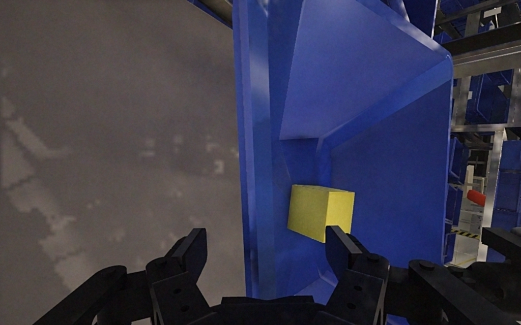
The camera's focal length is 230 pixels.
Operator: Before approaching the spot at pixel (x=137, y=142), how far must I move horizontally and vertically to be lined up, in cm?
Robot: 17.0 left and 5.8 up
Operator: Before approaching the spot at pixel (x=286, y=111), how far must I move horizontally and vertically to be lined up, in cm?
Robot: 2.3 right and 9.1 up
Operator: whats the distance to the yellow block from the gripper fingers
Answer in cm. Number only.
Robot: 14.7
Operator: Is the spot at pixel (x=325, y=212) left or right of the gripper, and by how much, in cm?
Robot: 7.0 right
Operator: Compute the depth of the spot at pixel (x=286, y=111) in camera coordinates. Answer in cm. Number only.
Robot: 23.5
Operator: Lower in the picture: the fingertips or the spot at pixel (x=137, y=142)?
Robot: the fingertips
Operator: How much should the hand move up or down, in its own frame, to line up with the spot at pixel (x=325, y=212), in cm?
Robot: 2.1 down
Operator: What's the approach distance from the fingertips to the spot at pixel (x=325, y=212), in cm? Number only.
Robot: 11.6
